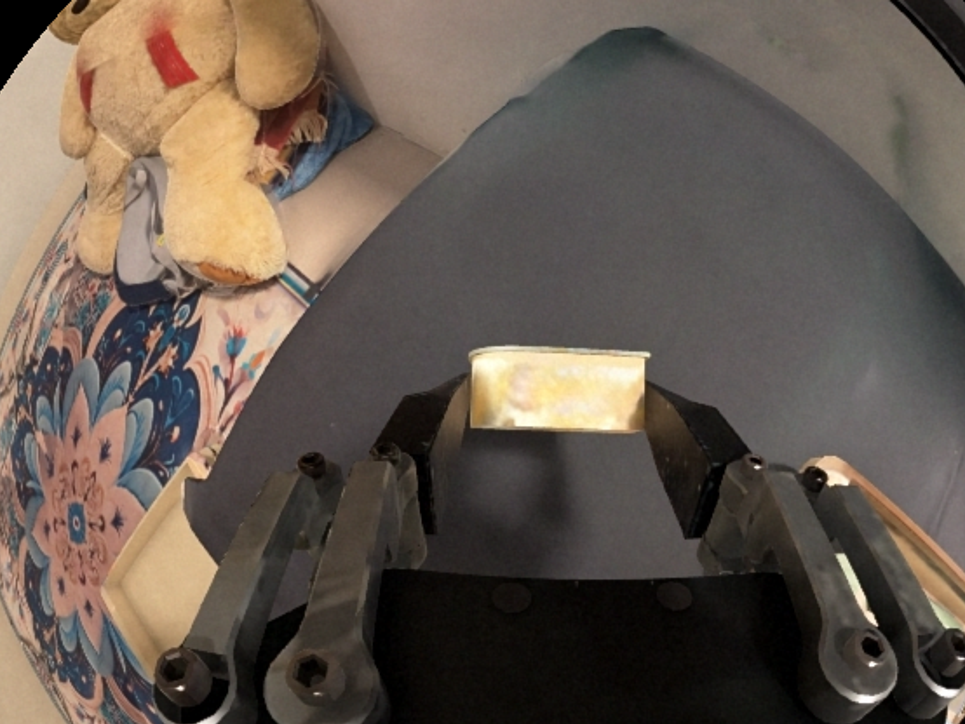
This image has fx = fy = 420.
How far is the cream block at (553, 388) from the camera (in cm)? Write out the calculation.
True size ≈ 5.2 cm
Opposite edges: (472, 386), (644, 392)
Size in the image = √((644 - 472)² + (392 - 386)²) = 172 px
Depth = focal length · true size / size in the image = 420 · 5.2 / 172 = 12.7 cm
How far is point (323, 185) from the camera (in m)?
0.667
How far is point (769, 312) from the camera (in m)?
0.223
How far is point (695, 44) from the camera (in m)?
0.250
